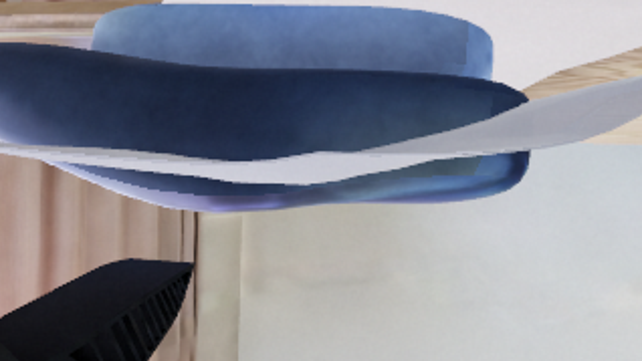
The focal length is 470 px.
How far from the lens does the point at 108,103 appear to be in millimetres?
166

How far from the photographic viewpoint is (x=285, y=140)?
0.489 feet

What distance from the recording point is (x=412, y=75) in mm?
152

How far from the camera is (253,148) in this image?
0.151 m

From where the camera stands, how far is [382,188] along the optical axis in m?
0.153

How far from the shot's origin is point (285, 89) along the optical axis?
0.151 metres

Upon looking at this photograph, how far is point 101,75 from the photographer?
0.170 metres

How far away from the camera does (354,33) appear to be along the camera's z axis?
0.217 m
